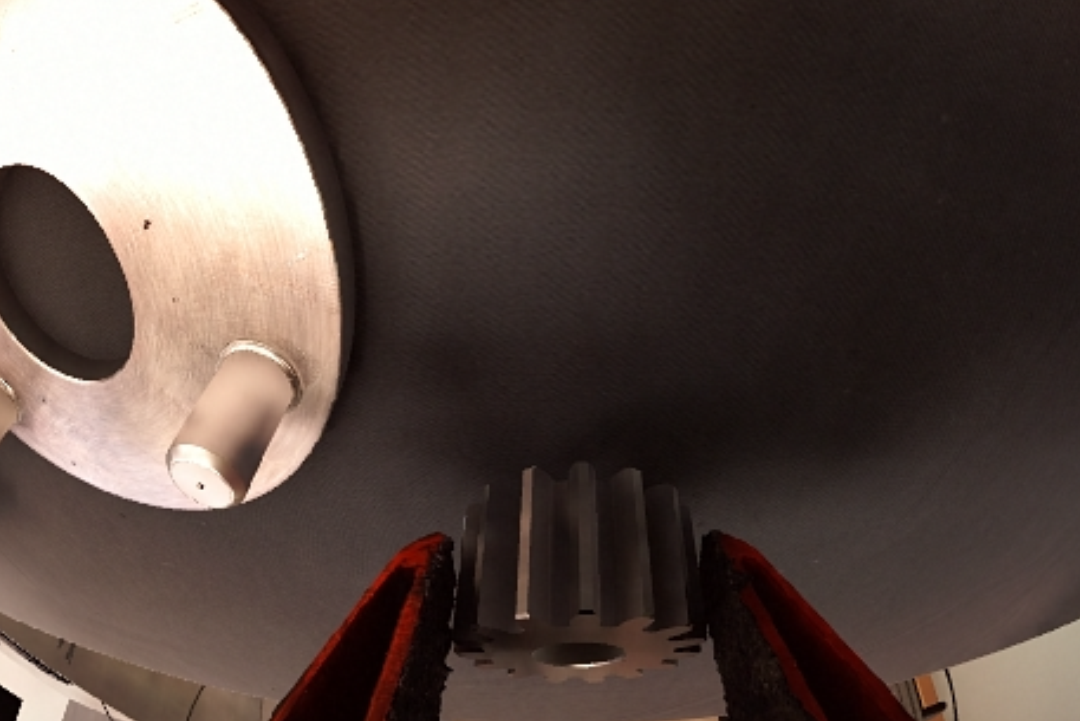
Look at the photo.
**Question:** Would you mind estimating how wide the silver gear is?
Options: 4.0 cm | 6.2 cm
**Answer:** 4.0 cm

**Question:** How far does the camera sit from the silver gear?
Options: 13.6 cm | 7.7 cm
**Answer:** 7.7 cm

